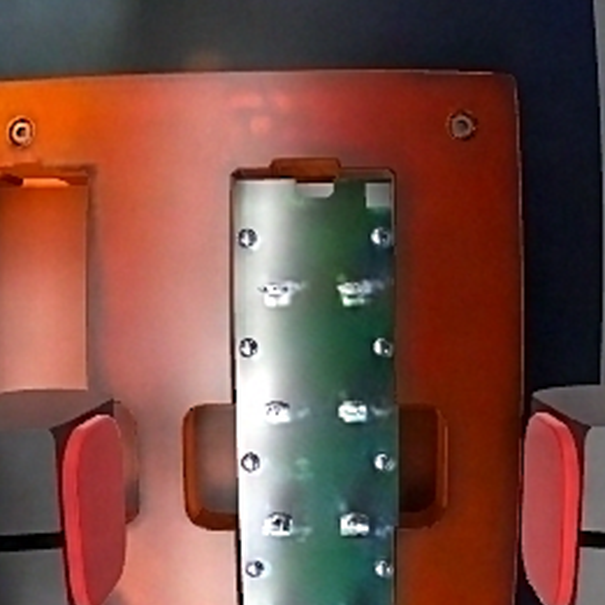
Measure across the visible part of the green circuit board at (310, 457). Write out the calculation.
True size ≈ 4.2 cm
Opposite edges: (239, 459), (398, 456)
Apparent size = sqrt((398 - 239)^2 + (459 - 456)^2) = 159 px
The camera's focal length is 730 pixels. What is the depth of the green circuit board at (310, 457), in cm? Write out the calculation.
Depth = focal length * true size / apparent size = 730 * 4.2 / 159 = 19.3 cm
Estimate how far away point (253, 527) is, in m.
0.183
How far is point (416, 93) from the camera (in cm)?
18.9
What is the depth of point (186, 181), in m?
0.187
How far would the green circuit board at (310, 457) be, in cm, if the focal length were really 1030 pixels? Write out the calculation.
Depth = focal length * true size / apparent size = 1030 * 4.2 / 159 = 27.2 cm
